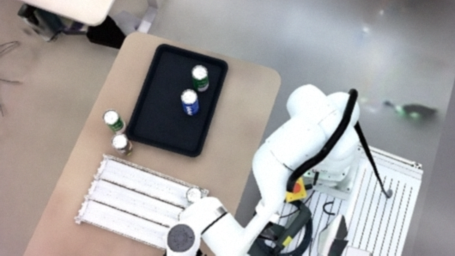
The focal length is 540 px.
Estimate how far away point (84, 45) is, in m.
2.923
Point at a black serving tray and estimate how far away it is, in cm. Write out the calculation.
Pixel: (152, 116)
Edge pixels: (161, 148), (192, 51)
Span in pixels = sqrt((192 - 161)**2 + (148 - 51)**2) = 102 px
Actual span ~ 37.7 cm
Depth = focal length * actual span / span in pixels = 540 * 37.7 / 102 = 199.6 cm
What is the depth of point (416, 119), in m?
2.959
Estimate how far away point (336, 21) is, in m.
3.098
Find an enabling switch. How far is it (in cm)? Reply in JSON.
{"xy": [298, 222], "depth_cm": 195.4}
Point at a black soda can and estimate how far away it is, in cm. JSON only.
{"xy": [124, 149], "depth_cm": 178.3}
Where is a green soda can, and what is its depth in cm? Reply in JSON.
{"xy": [199, 86], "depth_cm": 189.9}
